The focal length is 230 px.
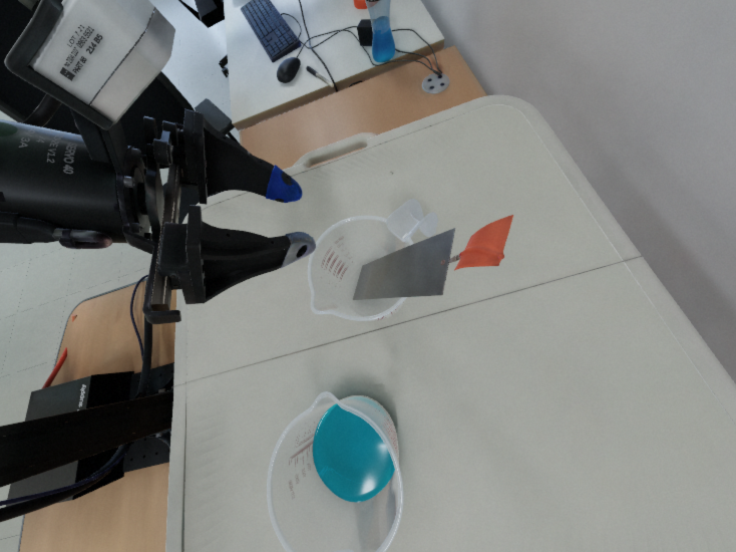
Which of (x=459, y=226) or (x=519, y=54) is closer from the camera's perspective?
(x=459, y=226)

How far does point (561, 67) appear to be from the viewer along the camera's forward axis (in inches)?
16.38

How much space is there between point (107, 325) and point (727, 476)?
103.7 centimetres

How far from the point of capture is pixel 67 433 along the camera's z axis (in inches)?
11.72

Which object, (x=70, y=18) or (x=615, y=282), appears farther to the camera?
(x=615, y=282)

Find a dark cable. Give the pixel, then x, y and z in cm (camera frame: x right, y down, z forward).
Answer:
(24, 498), at (-45.3, 29.3, 30.5)

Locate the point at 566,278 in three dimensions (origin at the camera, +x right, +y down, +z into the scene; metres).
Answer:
(0.204, 0.003, 0.238)

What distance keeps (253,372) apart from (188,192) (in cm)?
126.1

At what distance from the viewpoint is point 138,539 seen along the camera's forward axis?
0.438m

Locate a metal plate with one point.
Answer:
[398, 267]

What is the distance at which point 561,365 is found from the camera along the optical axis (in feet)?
0.714

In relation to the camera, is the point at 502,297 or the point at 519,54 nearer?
the point at 502,297

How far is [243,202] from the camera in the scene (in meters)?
0.351

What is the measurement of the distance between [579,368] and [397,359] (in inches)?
6.58

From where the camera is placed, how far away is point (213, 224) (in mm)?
349

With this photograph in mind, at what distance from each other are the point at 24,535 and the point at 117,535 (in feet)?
0.776

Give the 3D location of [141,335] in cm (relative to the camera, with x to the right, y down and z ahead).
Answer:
(-55.6, 14.7, 56.8)

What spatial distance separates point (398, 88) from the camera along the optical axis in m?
0.659

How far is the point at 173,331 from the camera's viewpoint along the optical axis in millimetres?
554
